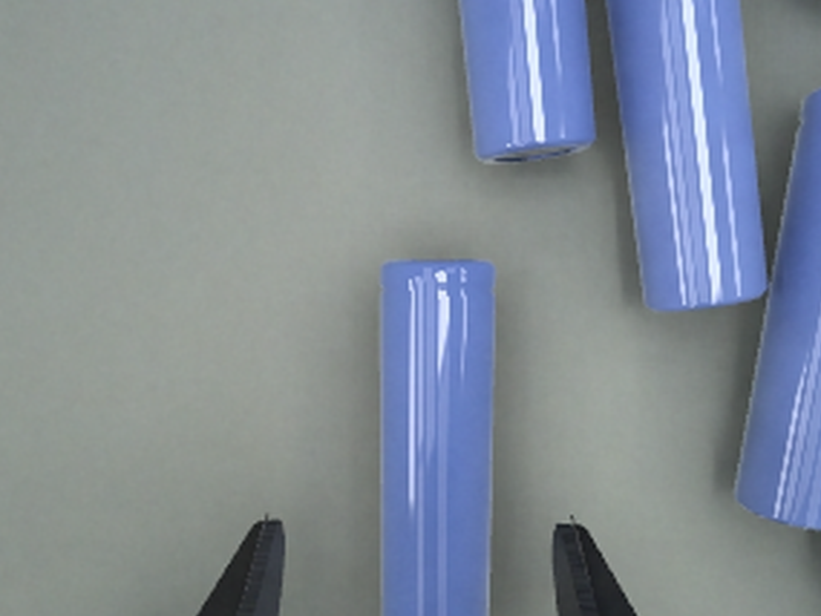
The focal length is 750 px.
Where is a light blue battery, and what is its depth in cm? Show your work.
Position in the image: (442, 295)
Endpoints: (380, 467), (492, 467)
Span in the image = 492 - 380 = 112 px
Physical span ~ 1.7 cm
Depth = focal length * physical span / span in the image = 750 * 1.7 / 112 = 11.4 cm
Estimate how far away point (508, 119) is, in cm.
10.4
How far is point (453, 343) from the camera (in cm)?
10.9
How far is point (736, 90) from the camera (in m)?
0.10
